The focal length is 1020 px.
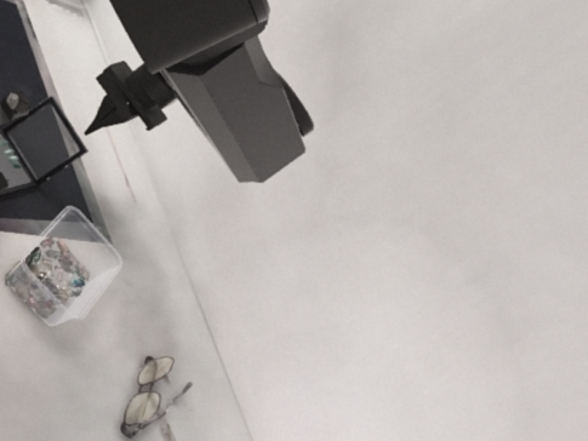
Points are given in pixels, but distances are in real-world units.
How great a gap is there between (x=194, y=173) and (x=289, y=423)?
42.7 cm

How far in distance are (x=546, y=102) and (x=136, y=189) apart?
0.67 metres

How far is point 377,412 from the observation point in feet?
4.64

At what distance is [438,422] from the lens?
136.4cm

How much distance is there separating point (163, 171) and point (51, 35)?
281 millimetres

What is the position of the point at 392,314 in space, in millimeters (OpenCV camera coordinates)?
(138, 132, 1417)

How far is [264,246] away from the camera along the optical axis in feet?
5.07

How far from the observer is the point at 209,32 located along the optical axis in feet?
2.51

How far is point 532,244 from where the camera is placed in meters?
1.31

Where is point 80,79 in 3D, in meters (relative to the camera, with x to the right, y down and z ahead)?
(-0.344, -0.228, 1.669)

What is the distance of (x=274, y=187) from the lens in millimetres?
1545

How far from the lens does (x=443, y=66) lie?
4.615ft

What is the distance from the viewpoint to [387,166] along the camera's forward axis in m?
1.44

